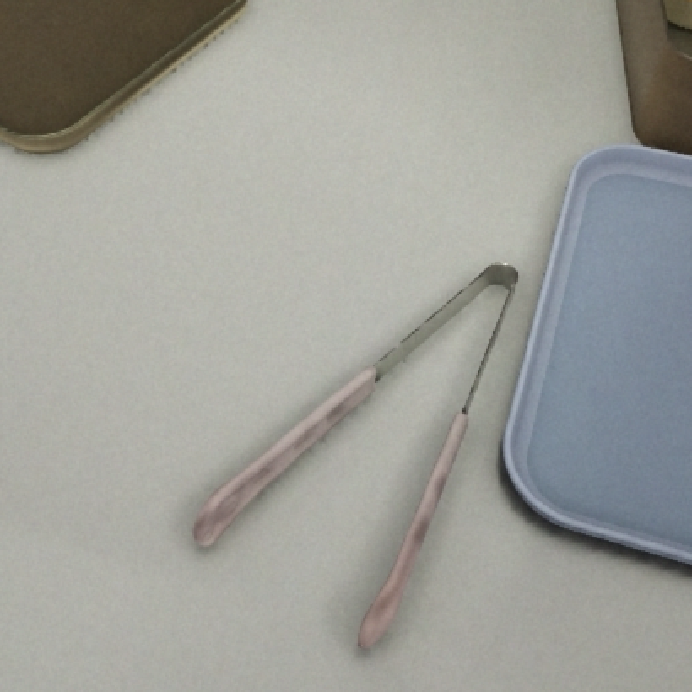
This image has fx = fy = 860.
Tell me if the spot at <372, 380> is nearer to the camera than 800 mm. True or false?
true

What's the depth to the spot at <135, 402>?
Close to 352 mm.

Guess how far the spot at <421, 91> is from the lens.
Around 483 mm.

I wonder if the spot at <451, 613> is further away from the camera than the spot at <102, 218>. True or false?
false

What's the depth of the spot at <571, 459> in this frame?
Roughly 331 mm from the viewpoint.

distance from camera to the spot at <26, 448>?
It's roughly 338 mm from the lens.

